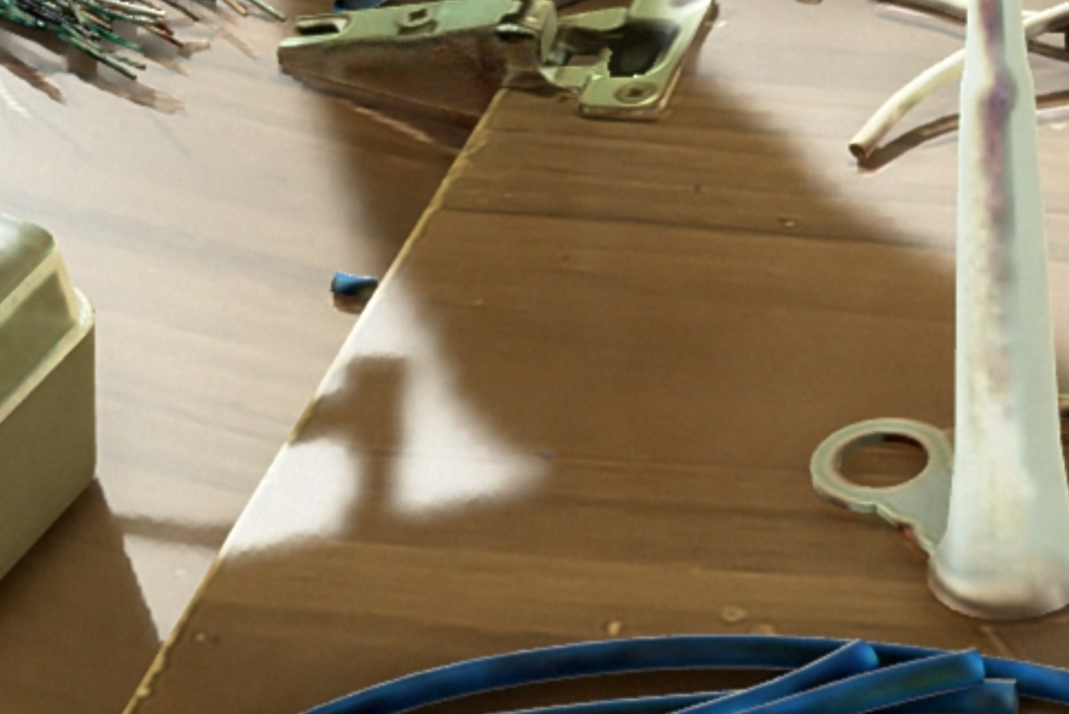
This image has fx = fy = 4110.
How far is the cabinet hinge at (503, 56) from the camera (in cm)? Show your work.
Physical size ≈ 7.9 cm
Opposite edges: (285, 66), (693, 48)
Size in the image = √((693 - 285)² + (66 - 48)²) = 408 px
Distance = focal length · physical size / size in the image = 4110 · 7.9 / 408 = 79.6 cm
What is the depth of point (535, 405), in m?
0.669
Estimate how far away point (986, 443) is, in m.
0.598
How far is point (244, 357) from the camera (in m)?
0.706
